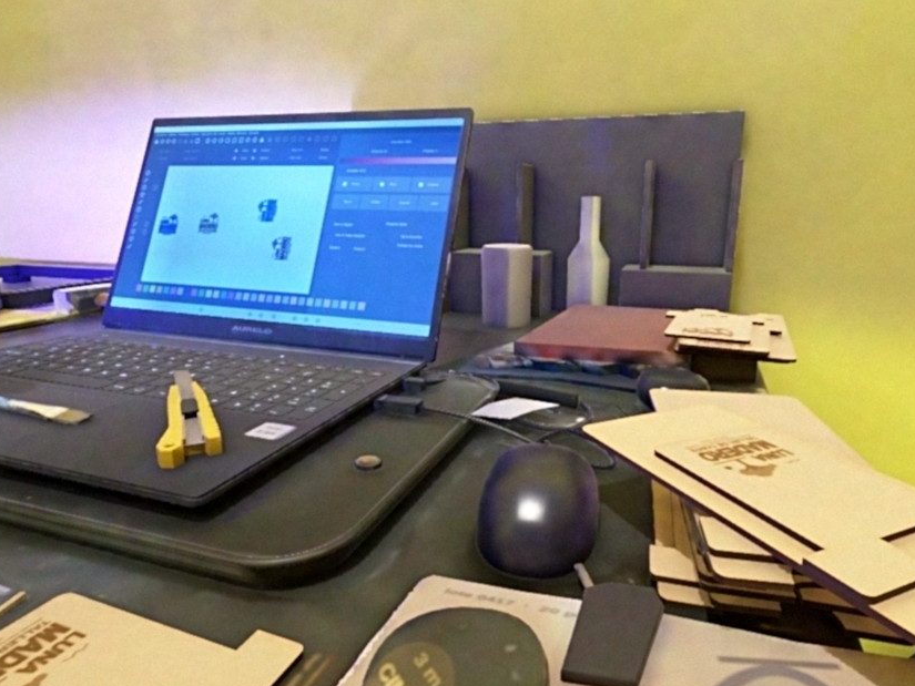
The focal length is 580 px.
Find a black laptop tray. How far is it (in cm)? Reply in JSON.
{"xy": [315, 507], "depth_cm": 26.6}
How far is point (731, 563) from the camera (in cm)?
19.2
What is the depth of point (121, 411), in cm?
34.7
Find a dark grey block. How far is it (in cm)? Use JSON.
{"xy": [596, 659], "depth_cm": 17.9}
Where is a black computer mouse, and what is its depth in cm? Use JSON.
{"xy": [557, 483], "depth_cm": 25.5}
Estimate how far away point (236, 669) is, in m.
0.189
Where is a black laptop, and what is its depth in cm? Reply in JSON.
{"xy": [298, 328], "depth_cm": 51.0}
